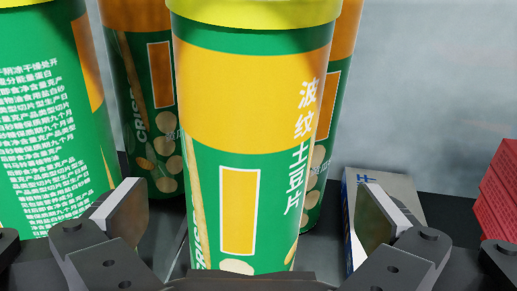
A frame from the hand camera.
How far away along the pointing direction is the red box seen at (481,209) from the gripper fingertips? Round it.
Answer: 0.12 m ahead.
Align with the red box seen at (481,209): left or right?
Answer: right
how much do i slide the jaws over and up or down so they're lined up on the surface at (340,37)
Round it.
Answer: 0.06 m to the right and 0.07 m up to line up with the surface at (340,37).
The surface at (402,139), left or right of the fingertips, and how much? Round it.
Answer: About 0.15 m to the right.
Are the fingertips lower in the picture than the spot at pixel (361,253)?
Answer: No.
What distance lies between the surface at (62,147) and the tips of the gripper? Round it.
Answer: 0.09 m from the fingertips.
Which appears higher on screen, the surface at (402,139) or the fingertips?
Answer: In the shot, the surface at (402,139) appears higher than the fingertips.
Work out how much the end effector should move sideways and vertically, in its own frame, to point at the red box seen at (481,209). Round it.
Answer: The sideways and vertical offset from the gripper's axis to the red box seen at (481,209) is 0.18 m to the right and 0.07 m down.
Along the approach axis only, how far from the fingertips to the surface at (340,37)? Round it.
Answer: 0.10 m.
